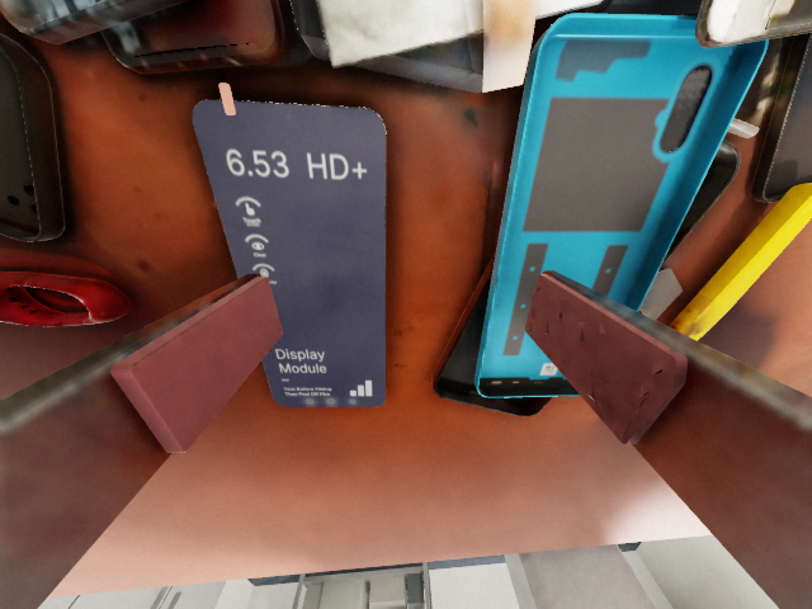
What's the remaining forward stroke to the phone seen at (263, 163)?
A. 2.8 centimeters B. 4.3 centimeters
B. 4.3 centimeters
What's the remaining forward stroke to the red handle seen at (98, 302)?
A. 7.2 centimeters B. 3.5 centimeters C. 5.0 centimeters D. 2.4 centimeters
B. 3.5 centimeters
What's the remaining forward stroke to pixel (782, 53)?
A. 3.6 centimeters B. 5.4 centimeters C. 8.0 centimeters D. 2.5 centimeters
B. 5.4 centimeters
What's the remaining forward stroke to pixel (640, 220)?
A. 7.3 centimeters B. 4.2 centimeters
B. 4.2 centimeters
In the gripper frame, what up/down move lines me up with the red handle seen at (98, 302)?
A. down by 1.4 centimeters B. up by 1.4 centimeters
A. down by 1.4 centimeters
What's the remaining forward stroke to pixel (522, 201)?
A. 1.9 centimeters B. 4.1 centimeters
B. 4.1 centimeters
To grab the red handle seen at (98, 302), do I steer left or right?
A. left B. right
A. left
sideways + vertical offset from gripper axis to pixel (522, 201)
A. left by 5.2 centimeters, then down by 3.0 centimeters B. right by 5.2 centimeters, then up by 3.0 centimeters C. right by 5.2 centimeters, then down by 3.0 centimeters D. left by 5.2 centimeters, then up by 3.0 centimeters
B. right by 5.2 centimeters, then up by 3.0 centimeters
